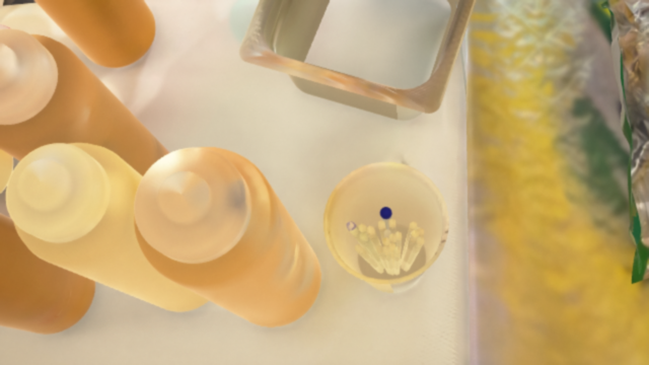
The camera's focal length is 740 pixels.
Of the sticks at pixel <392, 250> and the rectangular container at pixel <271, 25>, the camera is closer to the sticks.
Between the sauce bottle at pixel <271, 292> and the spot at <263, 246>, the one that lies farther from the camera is the sauce bottle at pixel <271, 292>.
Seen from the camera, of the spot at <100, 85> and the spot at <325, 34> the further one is the spot at <325, 34>.
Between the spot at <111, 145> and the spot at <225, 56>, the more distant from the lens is the spot at <225, 56>.
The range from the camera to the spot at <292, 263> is 53 centimeters.
